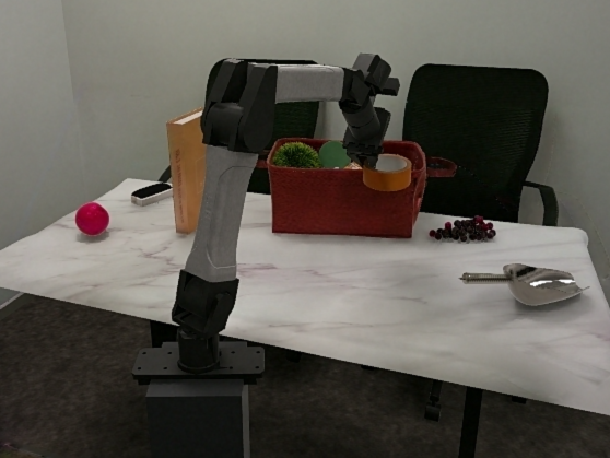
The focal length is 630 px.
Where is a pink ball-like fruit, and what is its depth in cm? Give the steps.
Position in the image: (94, 224)
Endpoints: (80, 207), (103, 231)
Apparent span = √((103 - 80)² + (231 - 207)²) = 33 px
Real span ≈ 7.4 cm
Distance from the camera = focal length × real span / apparent span = 630 × 7.4 / 33 = 141.3 cm
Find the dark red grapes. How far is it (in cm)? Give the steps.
Position in the image: (482, 227)
Endpoints: (429, 230), (492, 227)
Apparent span = √((492 - 429)² + (230 - 227)²) = 63 px
Real span ≈ 14.9 cm
Distance from the camera = focal length × real span / apparent span = 630 × 14.9 / 63 = 149.0 cm
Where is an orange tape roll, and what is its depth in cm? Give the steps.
Position in the image: (387, 179)
Endpoints: (362, 172), (410, 172)
Apparent span = 410 - 362 = 48 px
Real span ≈ 9.3 cm
Distance from the camera = focal length × real span / apparent span = 630 × 9.3 / 48 = 122.1 cm
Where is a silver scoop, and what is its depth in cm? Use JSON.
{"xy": [550, 290], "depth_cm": 110.1}
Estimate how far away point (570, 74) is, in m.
2.002
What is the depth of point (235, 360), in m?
0.974
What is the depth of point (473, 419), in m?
1.388
